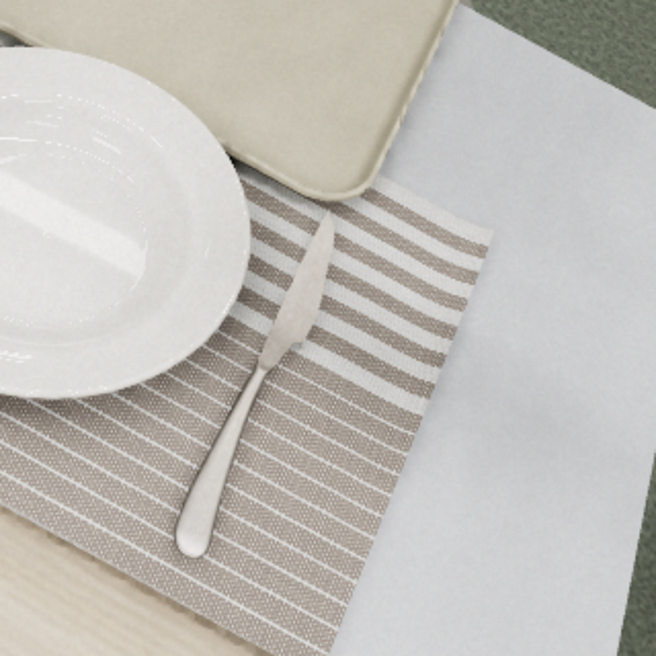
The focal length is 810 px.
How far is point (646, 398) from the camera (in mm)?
526

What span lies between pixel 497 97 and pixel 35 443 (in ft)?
1.360

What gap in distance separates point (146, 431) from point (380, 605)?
5.63 inches

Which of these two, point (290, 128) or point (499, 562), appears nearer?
point (499, 562)

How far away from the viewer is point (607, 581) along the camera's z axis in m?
0.454

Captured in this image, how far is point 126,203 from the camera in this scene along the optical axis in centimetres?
43.8

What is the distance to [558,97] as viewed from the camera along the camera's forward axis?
636 mm

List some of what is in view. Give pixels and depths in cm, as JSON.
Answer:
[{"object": "white deep plate", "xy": [23, 154], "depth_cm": 42.9}, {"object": "silver table knife", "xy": [197, 519], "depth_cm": 37.4}]

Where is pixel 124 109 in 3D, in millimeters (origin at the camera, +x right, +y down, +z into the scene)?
(-115, -120, 442)

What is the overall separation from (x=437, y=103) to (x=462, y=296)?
159 millimetres

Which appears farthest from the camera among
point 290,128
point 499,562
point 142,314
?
point 290,128

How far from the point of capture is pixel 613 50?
1951mm

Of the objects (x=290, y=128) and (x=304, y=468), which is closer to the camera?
(x=304, y=468)

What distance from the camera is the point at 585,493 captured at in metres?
0.476

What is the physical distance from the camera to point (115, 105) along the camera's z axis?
1.446 feet

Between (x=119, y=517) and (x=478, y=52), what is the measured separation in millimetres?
440

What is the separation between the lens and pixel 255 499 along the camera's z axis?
0.397 metres

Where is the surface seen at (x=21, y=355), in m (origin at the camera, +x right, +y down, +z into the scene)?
(-0.141, 0.013, 0.352)
